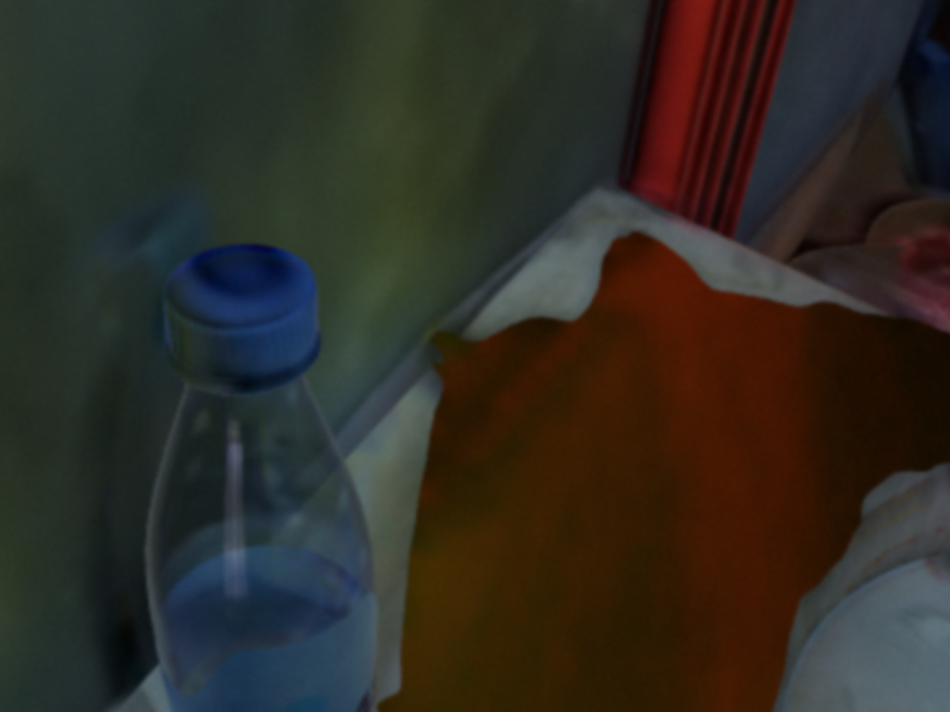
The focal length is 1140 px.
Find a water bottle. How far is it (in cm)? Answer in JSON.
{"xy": [254, 648], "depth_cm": 25.1}
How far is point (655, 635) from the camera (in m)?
0.364
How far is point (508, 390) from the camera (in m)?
0.425
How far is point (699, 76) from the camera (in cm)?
49.5
